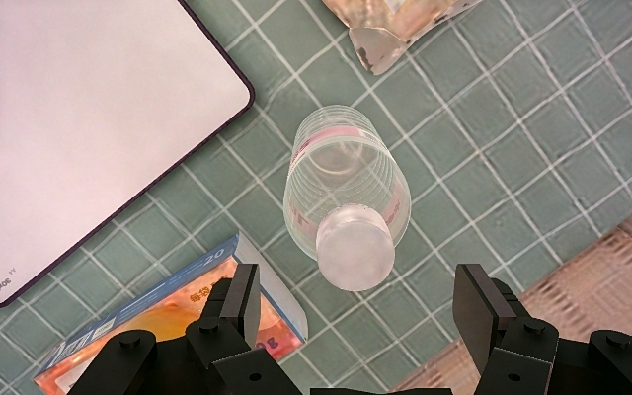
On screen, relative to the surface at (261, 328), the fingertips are higher.
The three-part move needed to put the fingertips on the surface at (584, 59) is 0.190 m right, 0.061 m up and 0.250 m forward.
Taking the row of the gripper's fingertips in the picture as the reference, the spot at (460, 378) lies below it.
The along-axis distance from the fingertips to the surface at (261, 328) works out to 0.199 m.
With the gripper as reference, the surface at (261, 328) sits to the left.
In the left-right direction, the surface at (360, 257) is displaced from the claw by 0.003 m right.
